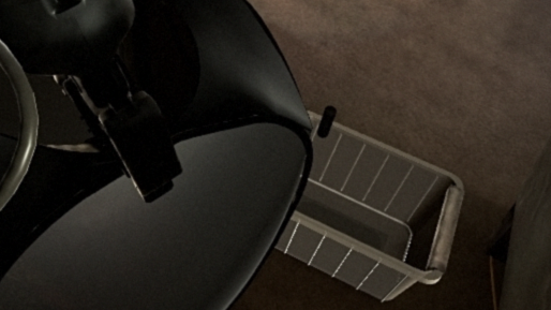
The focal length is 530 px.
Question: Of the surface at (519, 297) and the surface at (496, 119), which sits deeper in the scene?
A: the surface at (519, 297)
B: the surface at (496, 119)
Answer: B

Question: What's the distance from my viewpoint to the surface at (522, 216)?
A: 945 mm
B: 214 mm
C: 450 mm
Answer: A

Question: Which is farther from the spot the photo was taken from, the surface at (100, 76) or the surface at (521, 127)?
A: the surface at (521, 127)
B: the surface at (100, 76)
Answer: A

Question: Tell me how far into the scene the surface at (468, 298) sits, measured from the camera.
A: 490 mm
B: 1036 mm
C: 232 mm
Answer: B

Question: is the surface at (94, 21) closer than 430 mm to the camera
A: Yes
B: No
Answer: A

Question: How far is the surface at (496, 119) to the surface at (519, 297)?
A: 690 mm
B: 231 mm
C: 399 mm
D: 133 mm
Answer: A

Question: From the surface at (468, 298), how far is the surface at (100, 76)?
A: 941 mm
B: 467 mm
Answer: A

